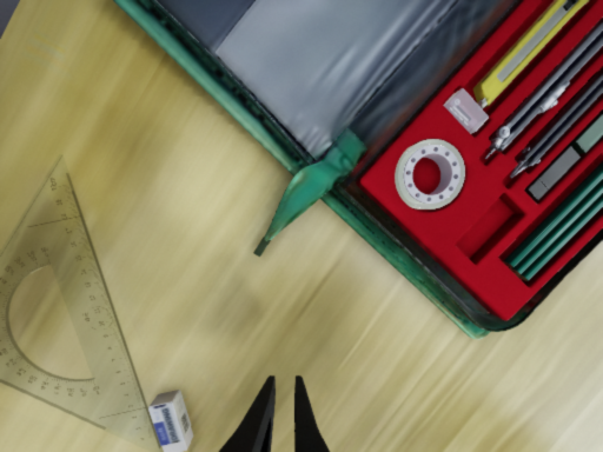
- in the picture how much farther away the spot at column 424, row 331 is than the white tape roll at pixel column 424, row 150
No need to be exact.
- 3 cm
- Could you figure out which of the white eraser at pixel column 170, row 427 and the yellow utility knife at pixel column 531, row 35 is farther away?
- the white eraser
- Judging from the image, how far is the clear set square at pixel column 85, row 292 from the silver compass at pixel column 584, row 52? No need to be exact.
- 37 cm
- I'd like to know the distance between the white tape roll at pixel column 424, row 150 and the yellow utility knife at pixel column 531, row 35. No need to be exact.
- 10 cm
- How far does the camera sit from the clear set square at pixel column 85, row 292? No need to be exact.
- 14 cm
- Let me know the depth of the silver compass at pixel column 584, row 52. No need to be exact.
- 12 cm
